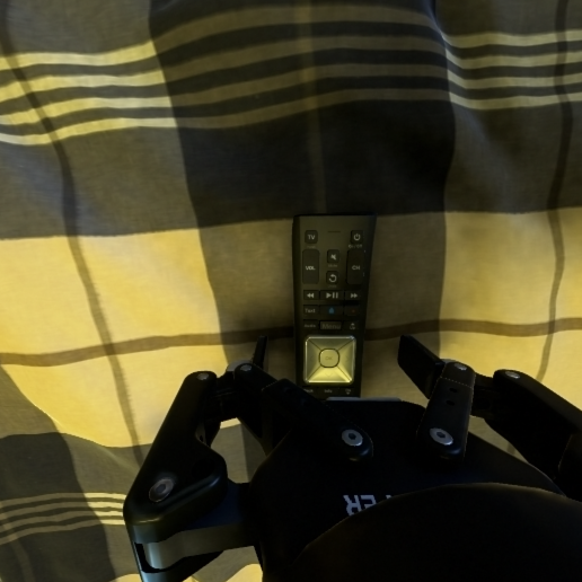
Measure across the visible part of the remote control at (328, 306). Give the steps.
Real size ≈ 4.7 cm
Edge pixels: (293, 306), (367, 306)
Size in pixels = 367 − 293 = 74 px
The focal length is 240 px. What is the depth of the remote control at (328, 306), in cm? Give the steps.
Depth = focal length × real size ÷ size in pixels = 240 × 4.7 ÷ 74 = 15.2 cm
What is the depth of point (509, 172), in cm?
14.2
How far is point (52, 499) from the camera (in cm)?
21.0
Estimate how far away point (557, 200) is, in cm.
15.1
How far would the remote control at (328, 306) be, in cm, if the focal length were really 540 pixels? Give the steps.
Depth = focal length × real size ÷ size in pixels = 540 × 4.7 ÷ 74 = 34.3 cm
